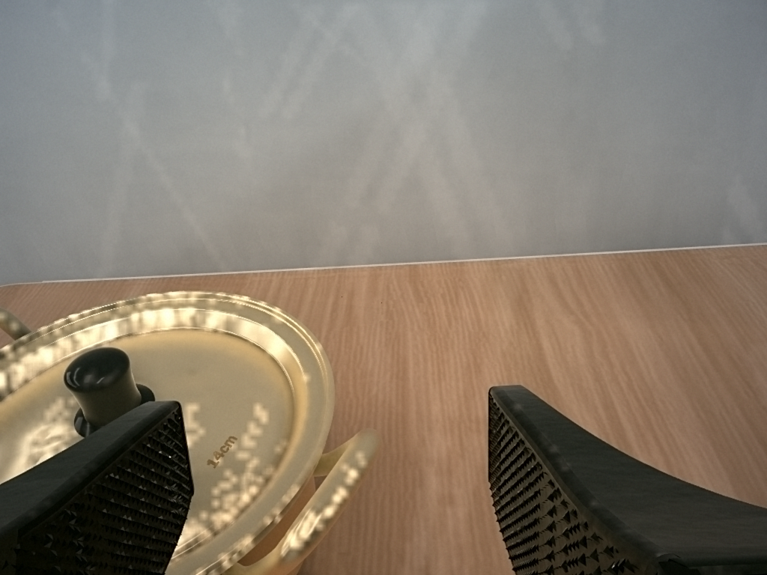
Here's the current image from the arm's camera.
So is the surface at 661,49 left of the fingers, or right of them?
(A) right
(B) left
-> A
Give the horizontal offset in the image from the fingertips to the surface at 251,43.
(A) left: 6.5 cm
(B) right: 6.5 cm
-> A
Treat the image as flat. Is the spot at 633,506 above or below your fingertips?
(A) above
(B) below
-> B
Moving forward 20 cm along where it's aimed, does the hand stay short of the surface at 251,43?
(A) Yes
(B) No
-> A
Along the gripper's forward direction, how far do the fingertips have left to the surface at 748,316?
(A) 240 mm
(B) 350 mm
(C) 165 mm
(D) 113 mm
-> A
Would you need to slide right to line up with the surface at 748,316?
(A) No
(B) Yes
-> B
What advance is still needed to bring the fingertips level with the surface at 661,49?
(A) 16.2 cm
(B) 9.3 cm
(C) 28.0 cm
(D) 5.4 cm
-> C
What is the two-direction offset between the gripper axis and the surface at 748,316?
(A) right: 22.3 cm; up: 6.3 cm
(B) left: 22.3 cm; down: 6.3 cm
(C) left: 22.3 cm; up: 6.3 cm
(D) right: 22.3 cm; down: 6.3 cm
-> D
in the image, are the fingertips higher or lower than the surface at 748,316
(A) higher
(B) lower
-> B
